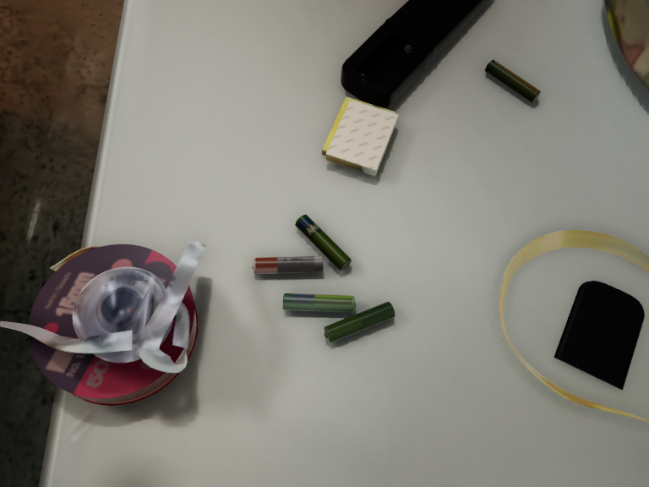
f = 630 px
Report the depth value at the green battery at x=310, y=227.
Approximately 40.5cm
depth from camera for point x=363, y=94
Approximately 45.6cm
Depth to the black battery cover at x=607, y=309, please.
Approximately 39.5cm
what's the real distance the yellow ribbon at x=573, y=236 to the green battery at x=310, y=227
Approximately 17.2cm
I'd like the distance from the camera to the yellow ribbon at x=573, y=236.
Approximately 41.5cm
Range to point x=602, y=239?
Approximately 41.4cm
